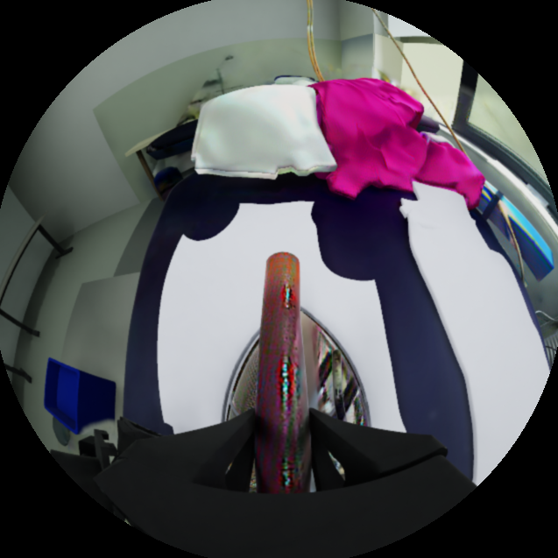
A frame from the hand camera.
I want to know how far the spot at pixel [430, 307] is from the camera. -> 20.1 cm
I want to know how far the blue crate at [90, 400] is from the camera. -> 58.3 cm
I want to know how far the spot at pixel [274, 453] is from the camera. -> 6.1 cm
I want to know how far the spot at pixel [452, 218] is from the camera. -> 27.0 cm
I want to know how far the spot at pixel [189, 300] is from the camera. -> 23.5 cm
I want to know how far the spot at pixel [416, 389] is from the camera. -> 15.4 cm
